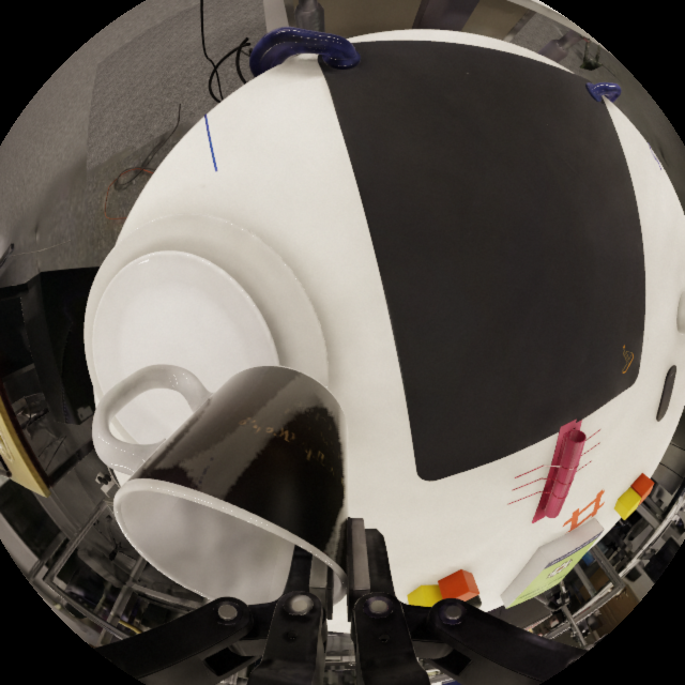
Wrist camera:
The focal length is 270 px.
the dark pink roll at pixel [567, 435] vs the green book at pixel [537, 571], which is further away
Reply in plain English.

Probably the green book.

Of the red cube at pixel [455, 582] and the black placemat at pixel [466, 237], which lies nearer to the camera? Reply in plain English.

It looks like the black placemat is nearer.

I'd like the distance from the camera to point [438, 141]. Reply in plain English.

Somewhere near 164 mm.

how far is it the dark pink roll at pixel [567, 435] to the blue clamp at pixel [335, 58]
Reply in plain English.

Around 453 mm.

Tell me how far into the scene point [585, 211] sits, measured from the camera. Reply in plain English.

It's 174 mm away.

